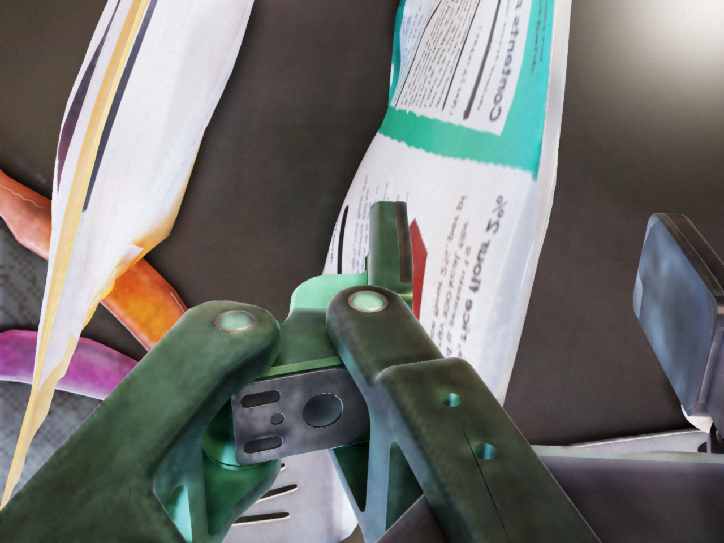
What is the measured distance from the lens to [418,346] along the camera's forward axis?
114 mm

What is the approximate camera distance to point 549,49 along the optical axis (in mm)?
160

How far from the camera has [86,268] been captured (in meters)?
0.188

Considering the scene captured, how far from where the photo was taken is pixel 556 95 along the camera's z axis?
0.125 meters

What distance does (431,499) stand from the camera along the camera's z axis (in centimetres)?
8.9

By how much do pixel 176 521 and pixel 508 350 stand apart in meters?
0.058

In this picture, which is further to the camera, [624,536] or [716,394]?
[716,394]

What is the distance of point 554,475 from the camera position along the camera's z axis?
95 mm

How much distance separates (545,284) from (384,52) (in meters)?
0.110

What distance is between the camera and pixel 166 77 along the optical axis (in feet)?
0.701

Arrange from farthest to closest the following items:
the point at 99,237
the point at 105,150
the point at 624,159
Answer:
the point at 624,159
the point at 99,237
the point at 105,150

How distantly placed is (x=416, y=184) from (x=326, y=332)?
0.107 metres

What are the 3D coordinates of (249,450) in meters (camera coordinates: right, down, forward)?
(-0.016, 0.025, 0.122)

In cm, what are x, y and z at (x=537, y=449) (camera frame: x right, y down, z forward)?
(2.0, 2.1, 10.1)

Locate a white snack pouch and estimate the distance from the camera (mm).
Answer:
(129, 126), 186 mm

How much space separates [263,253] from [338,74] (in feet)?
0.239

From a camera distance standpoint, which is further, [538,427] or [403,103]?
[538,427]

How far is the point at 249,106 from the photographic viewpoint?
31.9cm
